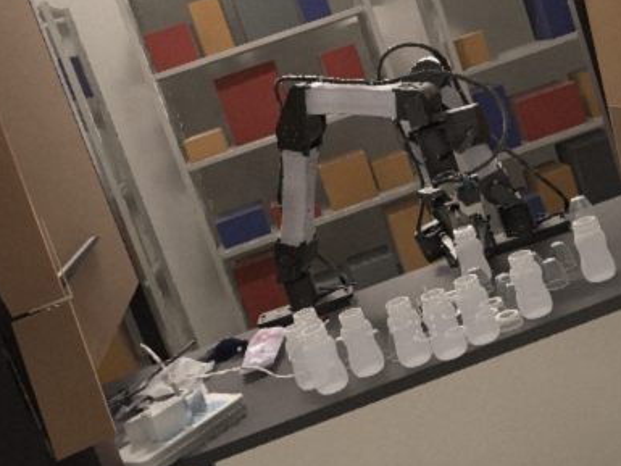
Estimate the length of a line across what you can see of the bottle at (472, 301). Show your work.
Physical size ~ 10.7 cm
Endpoints: (464, 275), (486, 343)
Apparent size = sqrt((486 - 464)**2 + (343 - 275)**2) = 71 px
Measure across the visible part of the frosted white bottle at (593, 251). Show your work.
Physical size ~ 7.8 cm
Endpoints: (589, 234), (601, 280)
Apparent size = sqrt((601 - 589)**2 + (280 - 234)**2) = 48 px
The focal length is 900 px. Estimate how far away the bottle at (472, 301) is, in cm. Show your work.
Distance = focal length * physical size / apparent size = 900 * 10.7 / 71 = 135.6 cm
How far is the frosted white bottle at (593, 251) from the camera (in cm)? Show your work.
Distance = focal length * physical size / apparent size = 900 * 7.8 / 48 = 146.2 cm
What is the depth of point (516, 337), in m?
1.36
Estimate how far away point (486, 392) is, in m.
2.98
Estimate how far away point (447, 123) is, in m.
1.57
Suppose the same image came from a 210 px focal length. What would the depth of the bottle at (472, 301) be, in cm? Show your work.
Distance = focal length * physical size / apparent size = 210 * 10.7 / 71 = 31.6 cm
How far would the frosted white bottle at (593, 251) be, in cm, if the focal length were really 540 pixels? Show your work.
Distance = focal length * physical size / apparent size = 540 * 7.8 / 48 = 87.8 cm
